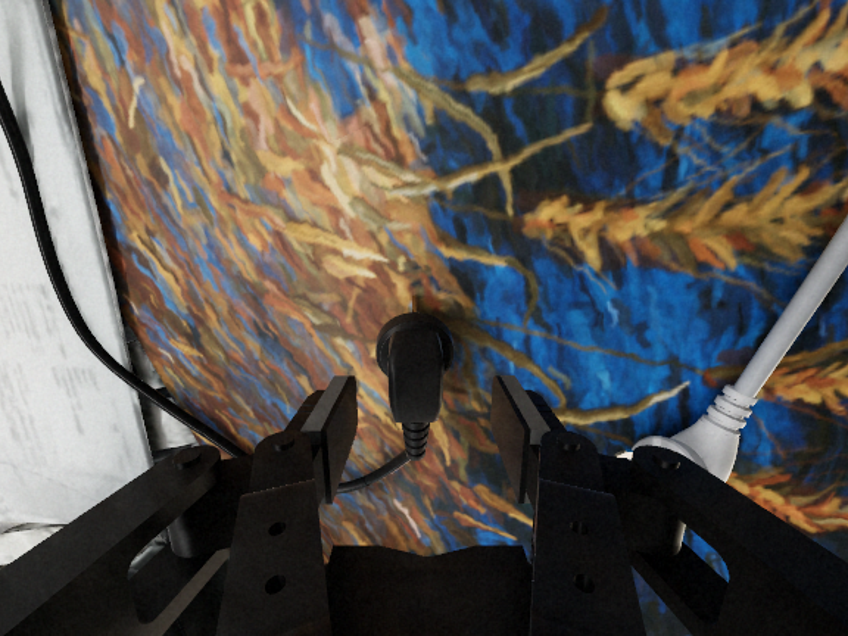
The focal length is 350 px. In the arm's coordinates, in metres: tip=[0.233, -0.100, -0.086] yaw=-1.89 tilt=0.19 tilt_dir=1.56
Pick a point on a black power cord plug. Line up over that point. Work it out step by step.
Black power cord plug: pixel (415, 392)
Spot straight below the gripper: (428, 393)
Gap right in the picture: about -0.004 m
Gap up in the picture: about 0.001 m
Picture right, in the arm's axes = (cos(yaw), sin(yaw)) = (cos(-1.89), sin(-1.89)) = (-0.314, -0.949)
Picture up, in the arm's axes = (-sin(yaw), cos(yaw)) = (0.949, -0.314)
Move = gap right * picture right + gap up * picture up = -0.004 * (-0.314, -0.949) + 0.001 * (0.949, -0.314) = (0.002, 0.003) m
Target = tip + move = (0.233, -0.100) + (0.002, 0.003) = (0.235, -0.097) m
Length of the move = sqrt(0.002^2 + 0.003^2) = 0.004 m
Lined up to begin with (within 0.02 m)? 0.004 < 0.02, so yes
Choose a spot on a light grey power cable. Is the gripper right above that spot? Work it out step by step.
Light grey power cable: pixel (808, 304)
Spot straight below the gripper: (428, 393)
Gap right in the picture: about 0.131 m
Gap up in the picture: about 0.033 m
Picture right, in the arm's axes = (cos(yaw), sin(yaw)) = (cos(-1.89), sin(-1.89)) = (-0.314, -0.949)
Picture up, in the arm's axes = (-sin(yaw), cos(yaw)) = (0.949, -0.314)
Move = gap right * picture right + gap up * picture up = 0.131 * (-0.314, -0.949) + 0.033 * (0.949, -0.314) = (-0.010, -0.135) m
Target = tip + move = (0.233, -0.100) + (-0.010, -0.135) = (0.223, -0.235) m
Length of the move = sqrt((-0.010)^2 + (-0.135)^2) = 0.135 m
Lined up (within 0.02 m)? 0.135 >= 0.02, so no
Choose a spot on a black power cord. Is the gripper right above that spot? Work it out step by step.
Black power cord: pixel (30, 184)
Spot straight below the gripper: (428, 393)
Gap right in the picture: about -0.202 m
Gap up in the picture: about 0.076 m
Picture right, in the arm's axes = (cos(yaw), sin(yaw)) = (cos(-1.89), sin(-1.89)) = (-0.314, -0.949)
Picture up, in the arm's axes = (-sin(yaw), cos(yaw)) = (0.949, -0.314)
Move = gap right * picture right + gap up * picture up = -0.202 * (-0.314, -0.949) + 0.076 * (0.949, -0.314) = (0.136, 0.168) m
Target = tip + move = (0.233, -0.100) + (0.136, 0.168) = (0.369, 0.068) m
Length of the move = sqrt(0.136^2 + 0.168^2) = 0.216 m
Lined up (within 0.02 m)? 0.216 >= 0.02, so no
